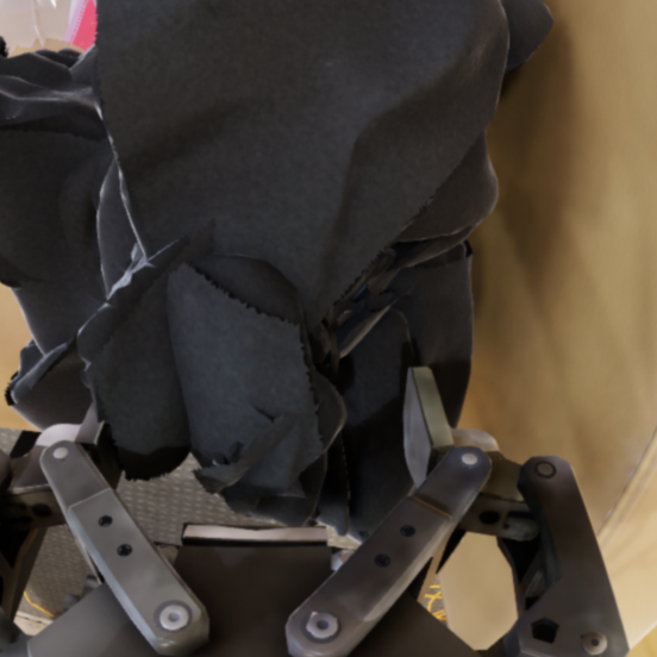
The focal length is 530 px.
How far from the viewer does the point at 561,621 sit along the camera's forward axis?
0.275 ft

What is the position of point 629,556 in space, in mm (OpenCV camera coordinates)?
(124, 97, 182)

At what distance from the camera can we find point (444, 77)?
0.13 metres

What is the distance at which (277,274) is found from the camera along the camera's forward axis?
5.36 inches

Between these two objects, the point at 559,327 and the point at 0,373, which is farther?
the point at 0,373

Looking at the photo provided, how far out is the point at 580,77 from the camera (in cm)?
18.1

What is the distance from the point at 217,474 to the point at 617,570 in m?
0.17

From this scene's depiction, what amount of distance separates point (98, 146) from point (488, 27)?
14.2 centimetres

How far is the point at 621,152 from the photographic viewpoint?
0.527 ft

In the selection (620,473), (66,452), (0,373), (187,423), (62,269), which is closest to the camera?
(66,452)

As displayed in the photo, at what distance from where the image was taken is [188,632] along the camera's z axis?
0.257 feet

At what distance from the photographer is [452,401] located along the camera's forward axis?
10.39 inches

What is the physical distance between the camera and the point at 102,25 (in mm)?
110

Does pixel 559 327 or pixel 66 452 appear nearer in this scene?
pixel 66 452

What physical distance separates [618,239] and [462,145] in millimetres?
71

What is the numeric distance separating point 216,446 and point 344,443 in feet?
0.23

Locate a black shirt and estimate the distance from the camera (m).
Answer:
[269,262], 0.137 m

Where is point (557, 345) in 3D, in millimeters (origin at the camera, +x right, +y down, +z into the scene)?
(100, 9, 217)
